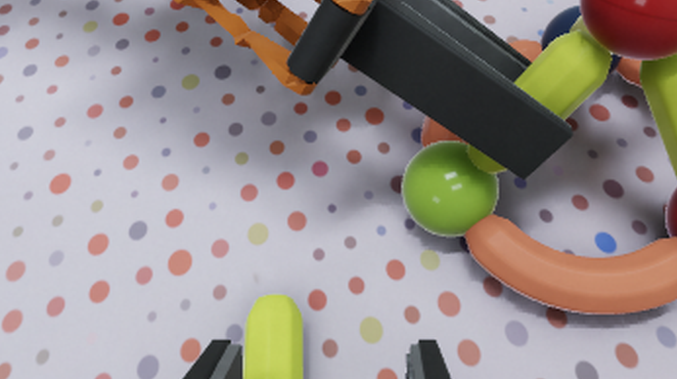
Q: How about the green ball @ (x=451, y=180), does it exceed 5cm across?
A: no
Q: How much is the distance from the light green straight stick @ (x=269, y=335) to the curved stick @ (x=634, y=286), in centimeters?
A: 11cm
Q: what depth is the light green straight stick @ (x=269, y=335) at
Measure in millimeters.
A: 162mm
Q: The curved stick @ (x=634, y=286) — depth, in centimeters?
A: 16cm
